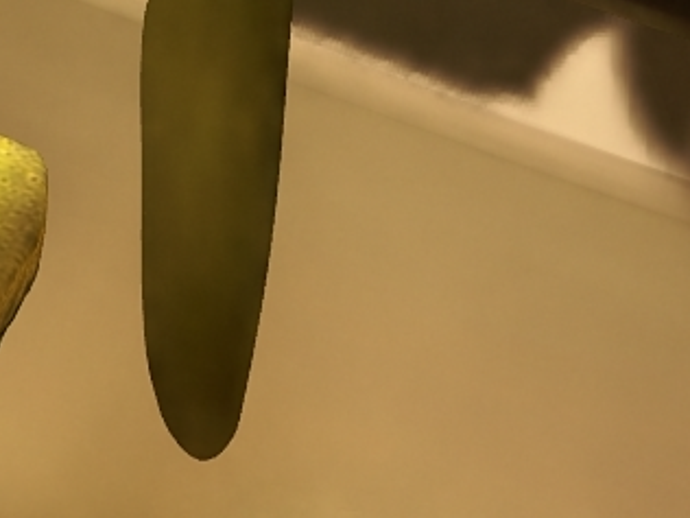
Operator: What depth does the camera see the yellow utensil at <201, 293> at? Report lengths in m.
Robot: 0.889 meters
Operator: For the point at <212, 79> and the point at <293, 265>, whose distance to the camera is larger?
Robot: The point at <293, 265>
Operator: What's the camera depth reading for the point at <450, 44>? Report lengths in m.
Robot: 1.097 meters
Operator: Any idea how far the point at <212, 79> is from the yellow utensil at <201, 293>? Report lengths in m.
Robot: 0.030 meters
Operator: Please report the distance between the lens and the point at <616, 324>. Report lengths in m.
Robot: 1.110 meters
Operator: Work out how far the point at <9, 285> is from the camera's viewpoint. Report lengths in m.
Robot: 1.066 meters
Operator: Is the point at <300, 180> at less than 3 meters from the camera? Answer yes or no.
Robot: Yes
